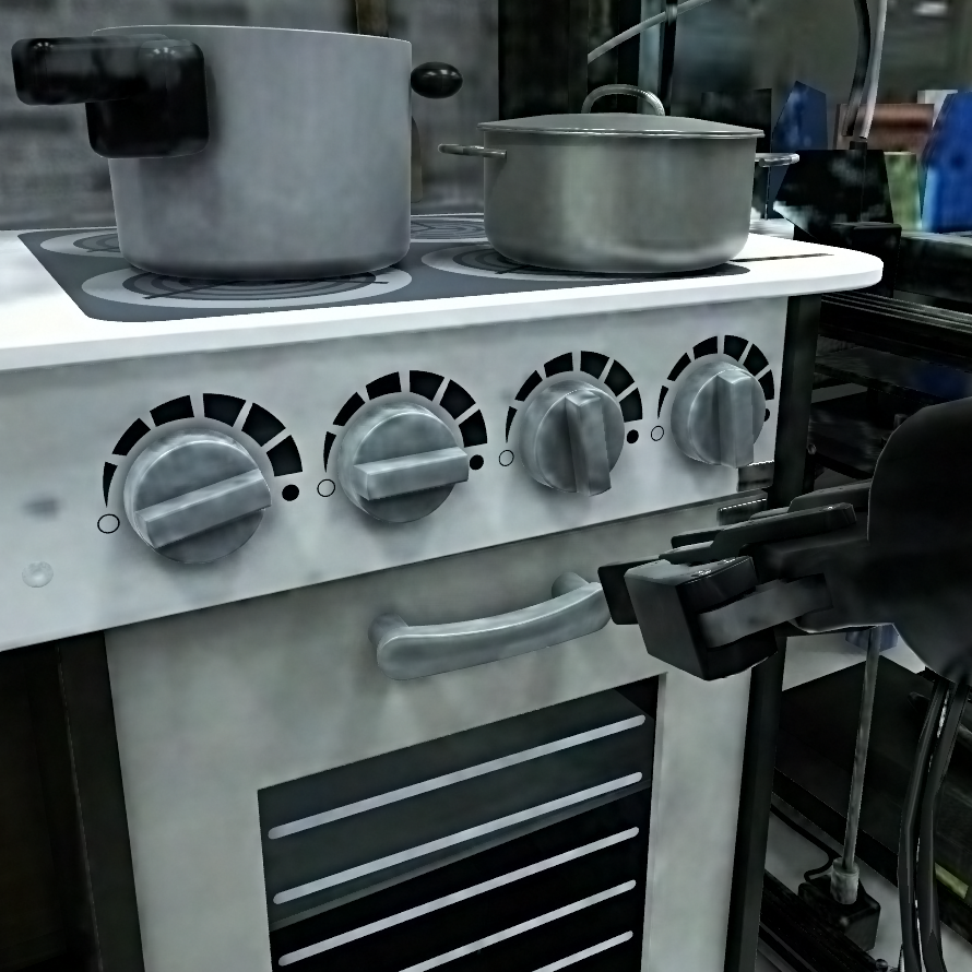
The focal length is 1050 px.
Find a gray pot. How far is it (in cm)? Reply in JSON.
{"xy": [274, 186], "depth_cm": 37.2}
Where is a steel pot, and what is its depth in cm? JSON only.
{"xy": [567, 184], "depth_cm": 40.1}
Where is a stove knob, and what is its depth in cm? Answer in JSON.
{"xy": [731, 406], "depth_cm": 42.5}
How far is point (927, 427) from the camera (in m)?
0.26
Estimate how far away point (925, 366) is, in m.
0.72
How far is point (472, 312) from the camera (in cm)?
35.7
